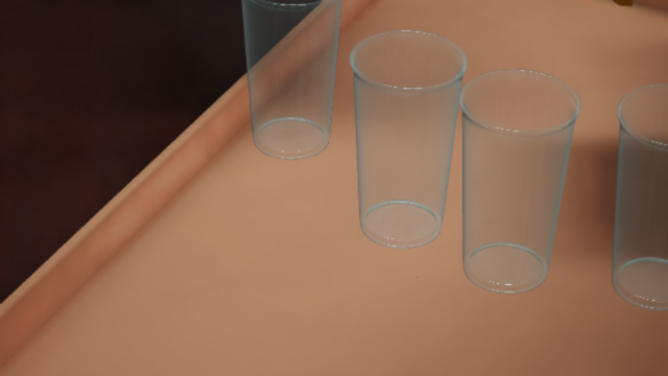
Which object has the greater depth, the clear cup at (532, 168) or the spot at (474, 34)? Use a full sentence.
From the camera's viewpoint, the farther of the clear cup at (532, 168) and the spot at (474, 34) is the spot at (474, 34).
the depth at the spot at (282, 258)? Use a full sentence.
The spot at (282, 258) sits 0.51m from the camera.
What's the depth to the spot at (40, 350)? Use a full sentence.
The distance between the camera and the spot at (40, 350) comes out to 0.48m.
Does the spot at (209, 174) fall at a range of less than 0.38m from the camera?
no
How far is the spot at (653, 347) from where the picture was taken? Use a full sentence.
The estimated depth of the spot at (653, 347) from the camera is 0.48m.
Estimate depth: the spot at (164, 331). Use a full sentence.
The scene depth at the spot at (164, 331) is 0.48m.
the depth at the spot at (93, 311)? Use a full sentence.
The range from the camera to the spot at (93, 311) is 0.49m.
